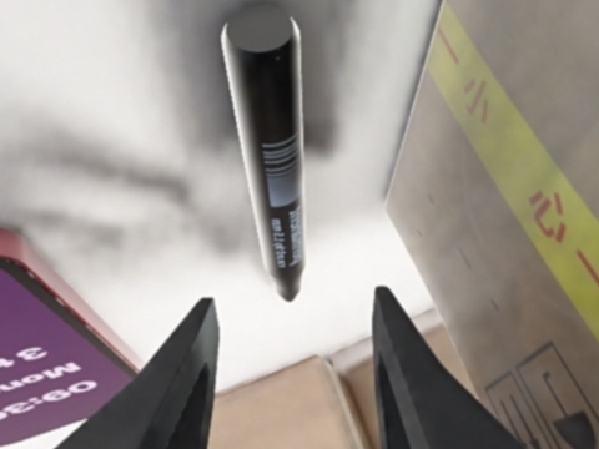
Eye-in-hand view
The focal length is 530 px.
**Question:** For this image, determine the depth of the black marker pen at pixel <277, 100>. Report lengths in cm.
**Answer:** The camera is 10.1 cm from the black marker pen at pixel <277, 100>.

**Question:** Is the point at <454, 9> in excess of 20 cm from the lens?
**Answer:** no

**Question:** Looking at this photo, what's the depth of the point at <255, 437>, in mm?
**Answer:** The depth is 313 mm.

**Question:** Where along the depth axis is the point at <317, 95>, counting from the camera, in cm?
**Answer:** Roughly 12.6 cm from the viewpoint.

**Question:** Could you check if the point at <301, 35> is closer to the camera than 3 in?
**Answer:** no

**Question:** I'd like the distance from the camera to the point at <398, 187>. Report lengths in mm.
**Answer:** The depth is 161 mm.

